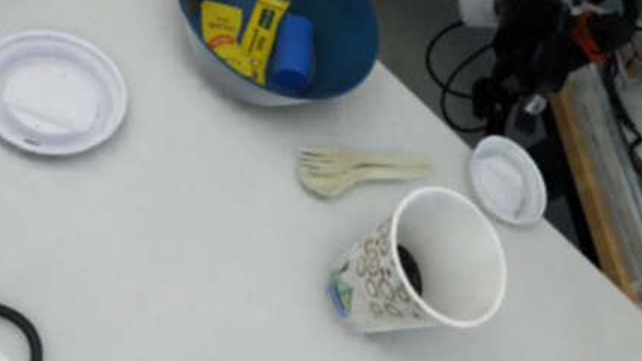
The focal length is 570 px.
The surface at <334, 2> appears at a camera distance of 50.9 centimeters.
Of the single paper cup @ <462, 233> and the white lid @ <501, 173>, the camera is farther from the white lid.
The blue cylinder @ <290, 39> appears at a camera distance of 48.2 centimeters.
